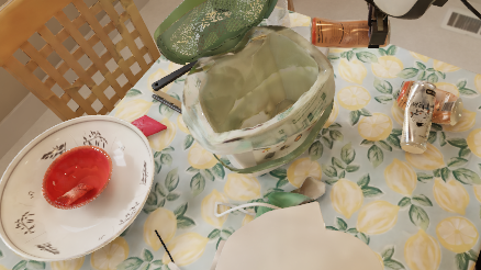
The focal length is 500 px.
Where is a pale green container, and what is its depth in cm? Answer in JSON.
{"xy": [277, 63], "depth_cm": 109.7}
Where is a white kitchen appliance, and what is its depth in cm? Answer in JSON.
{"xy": [305, 261], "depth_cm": 67.0}
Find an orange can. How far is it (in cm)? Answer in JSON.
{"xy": [343, 38], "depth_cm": 95.6}
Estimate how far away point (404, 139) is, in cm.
107.2
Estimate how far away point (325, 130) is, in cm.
115.8
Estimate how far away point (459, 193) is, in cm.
104.2
